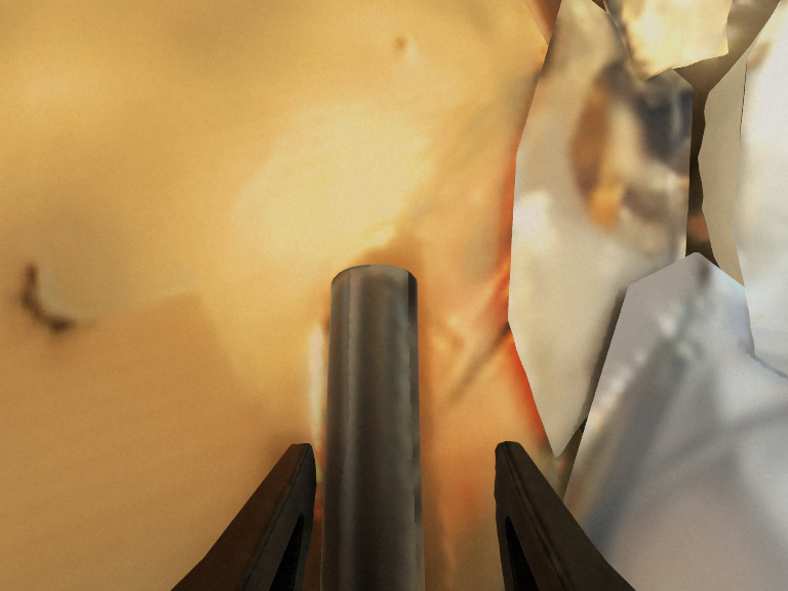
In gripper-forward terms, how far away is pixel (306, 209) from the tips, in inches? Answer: In the pointing direction, the distance still to close between the jaws and pixel (306, 209) is 2.8 inches.
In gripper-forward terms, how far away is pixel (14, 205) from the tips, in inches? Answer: In the pointing direction, the distance still to close between the jaws and pixel (14, 205) is 2.2 inches.
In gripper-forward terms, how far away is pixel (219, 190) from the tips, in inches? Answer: In the pointing direction, the distance still to close between the jaws and pixel (219, 190) is 2.8 inches.
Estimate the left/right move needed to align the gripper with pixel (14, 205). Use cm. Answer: Compared with the fingertips, pixel (14, 205) sits off to the side by 12.2 centimeters to the left.
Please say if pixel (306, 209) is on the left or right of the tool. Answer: In the photo, pixel (306, 209) is found to the left of the gripper.
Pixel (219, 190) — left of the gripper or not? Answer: yes
